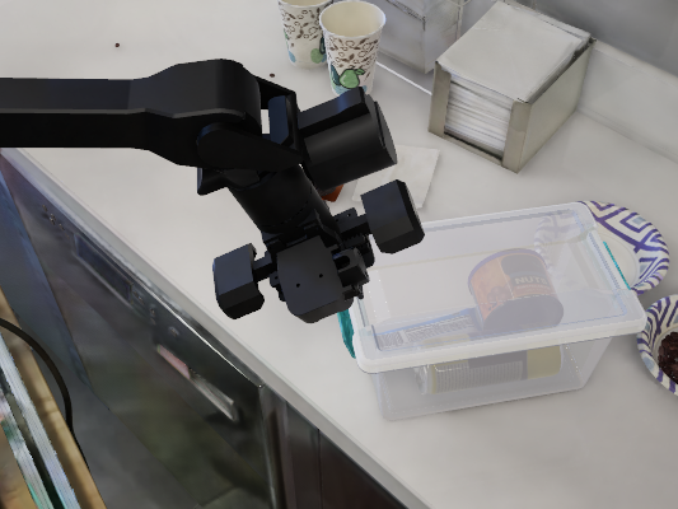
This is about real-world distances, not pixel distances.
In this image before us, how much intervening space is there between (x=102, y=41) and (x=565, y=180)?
0.73 meters

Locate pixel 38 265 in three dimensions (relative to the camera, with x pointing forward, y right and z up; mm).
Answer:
(1580, -554, -20)

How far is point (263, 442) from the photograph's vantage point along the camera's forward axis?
3.504 feet

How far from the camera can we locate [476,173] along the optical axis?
1.12 m

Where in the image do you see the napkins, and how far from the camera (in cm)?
(466,125), 113.6 cm

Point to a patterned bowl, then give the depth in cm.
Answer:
(657, 326), 92.7 cm

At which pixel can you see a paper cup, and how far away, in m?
(352,41), 1.132 m

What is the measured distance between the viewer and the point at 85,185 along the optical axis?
1.11 meters

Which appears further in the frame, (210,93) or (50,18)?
(50,18)

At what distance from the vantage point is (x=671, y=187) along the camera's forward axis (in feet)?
3.61

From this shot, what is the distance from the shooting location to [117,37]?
1.33 metres

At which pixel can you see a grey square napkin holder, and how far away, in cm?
(546, 124), 111.7 cm

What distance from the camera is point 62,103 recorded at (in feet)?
1.94

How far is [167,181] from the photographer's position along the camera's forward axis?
3.650ft

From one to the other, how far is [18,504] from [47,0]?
855 millimetres

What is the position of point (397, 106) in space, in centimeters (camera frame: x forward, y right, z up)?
(121.1, 8.2, 20.8)

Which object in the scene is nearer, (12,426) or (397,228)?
(397,228)

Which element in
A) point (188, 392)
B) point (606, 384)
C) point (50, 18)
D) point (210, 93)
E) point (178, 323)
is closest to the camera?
point (210, 93)

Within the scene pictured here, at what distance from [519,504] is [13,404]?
0.55 m

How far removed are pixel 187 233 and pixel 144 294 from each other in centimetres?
9.7

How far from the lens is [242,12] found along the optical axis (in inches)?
53.97
